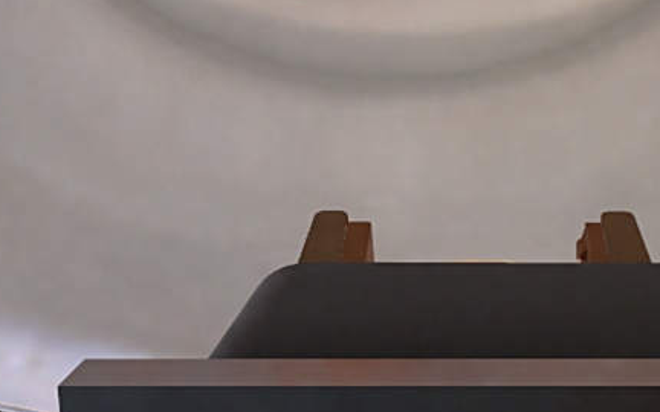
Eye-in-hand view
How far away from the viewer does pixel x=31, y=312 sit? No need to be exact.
16 centimeters
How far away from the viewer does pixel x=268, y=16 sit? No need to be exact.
20 centimeters
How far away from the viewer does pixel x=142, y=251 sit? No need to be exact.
17 centimeters
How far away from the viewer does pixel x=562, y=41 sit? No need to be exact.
20 centimeters
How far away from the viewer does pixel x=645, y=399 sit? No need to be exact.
3 centimeters
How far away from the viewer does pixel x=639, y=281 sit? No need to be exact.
4 centimeters
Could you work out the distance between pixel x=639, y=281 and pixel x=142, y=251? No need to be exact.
14 centimeters
